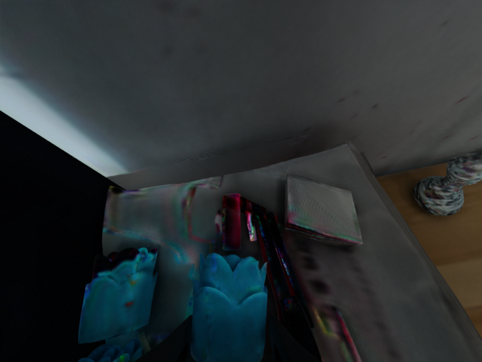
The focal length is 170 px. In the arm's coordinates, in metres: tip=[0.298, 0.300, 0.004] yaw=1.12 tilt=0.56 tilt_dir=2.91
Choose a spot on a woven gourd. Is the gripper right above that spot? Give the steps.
Woven gourd: pixel (464, 170)
Where the gripper would land: (236, 318)
Offset right in the image ≈ 0.303 m
Offset up in the image ≈ 0.155 m
Image right, in the arm's axes = (cos(yaw), sin(yaw)) = (cos(1.12), sin(1.12)) = (0.436, 0.900)
Image up, in the arm's axes = (-sin(yaw), cos(yaw)) = (-0.900, 0.436)
Move = offset right × image right + offset up × image up = 0.303 × (0.436, 0.900) + 0.155 × (-0.900, 0.436) = (-0.007, 0.340) m
New position = tip + move = (0.298, 0.300) + (-0.007, 0.340) = (0.291, 0.640) m
Distance to move = √((-0.007)² + 0.340²) = 0.340 m
Lined up (within 0.02 m)? 0.340 ≥ 0.02, so no
